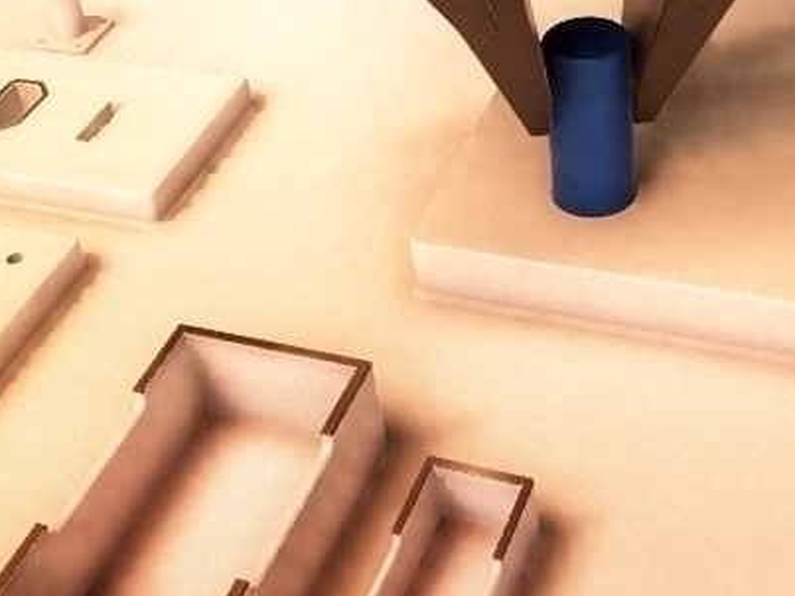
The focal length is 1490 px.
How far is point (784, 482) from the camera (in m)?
0.246
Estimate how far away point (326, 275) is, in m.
0.309
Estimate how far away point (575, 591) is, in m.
0.236
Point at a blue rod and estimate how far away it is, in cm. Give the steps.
Pixel: (588, 129)
Edge pixels: (583, 16), (598, 216)
Apparent size = √((598 − 583)² + (216 − 16)²) = 201 px
True size ≈ 3.9 cm
Depth = focal length × true size / apparent size = 1490 × 3.9 / 201 = 28.9 cm
